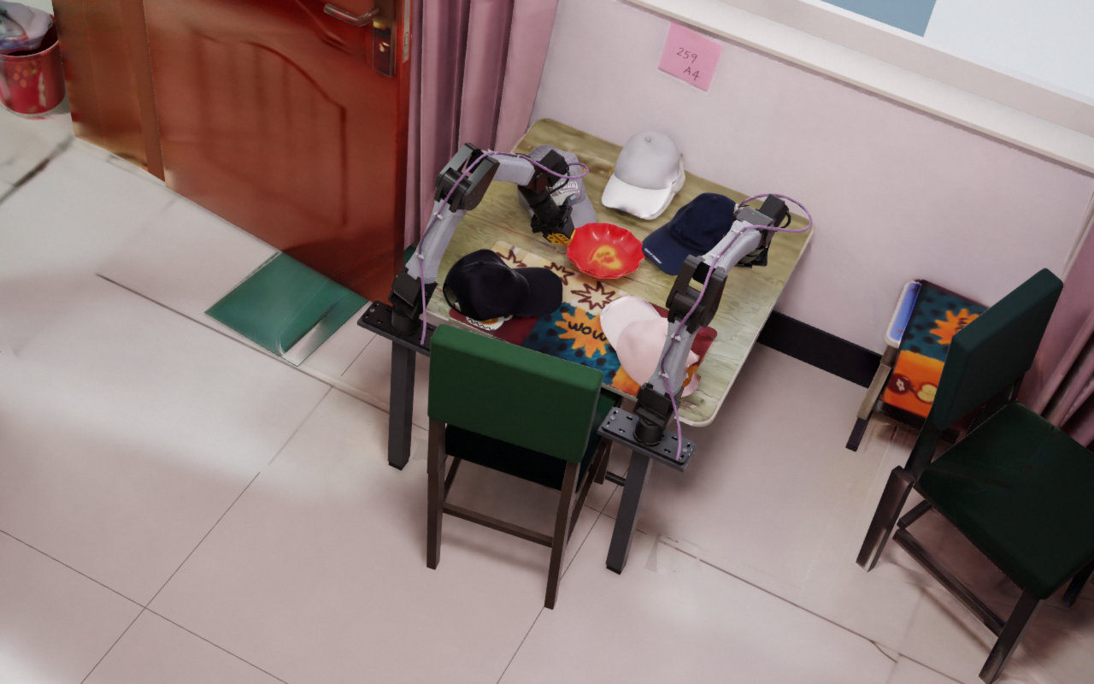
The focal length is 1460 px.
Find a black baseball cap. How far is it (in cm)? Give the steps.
Position in the image: (508, 291)
Opposite edges: (447, 273), (557, 309)
Apparent span = √((557 - 447)² + (309 - 273)²) = 116 px
Physical span ≈ 27.6 cm
Depth = focal length · physical span / apparent span = 1460 · 27.6 / 116 = 347.4 cm
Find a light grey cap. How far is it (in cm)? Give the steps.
Position in the image: (651, 155)
Opposite edges: (617, 162), (672, 185)
Apparent span = √((672 - 617)² + (185 - 162)²) = 60 px
Physical span ≈ 15.6 cm
Depth = focal length · physical span / apparent span = 1460 · 15.6 / 60 = 379.6 cm
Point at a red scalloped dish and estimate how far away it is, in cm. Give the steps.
Position in the image: (611, 244)
Opposite edges: (566, 250), (641, 250)
Apparent span = 641 - 566 = 75 px
Physical span ≈ 18.5 cm
Depth = focal length · physical span / apparent span = 1460 · 18.5 / 75 = 360.1 cm
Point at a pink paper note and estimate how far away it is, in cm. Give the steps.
Position in the image: (680, 57)
Opposite edges: (664, 44), (716, 68)
Apparent span = √((716 - 664)² + (68 - 44)²) = 57 px
Physical span ≈ 14.5 cm
Depth = focal length · physical span / apparent span = 1460 · 14.5 / 57 = 371.4 cm
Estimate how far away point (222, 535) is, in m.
3.53
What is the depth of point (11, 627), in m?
3.31
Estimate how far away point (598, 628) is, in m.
3.47
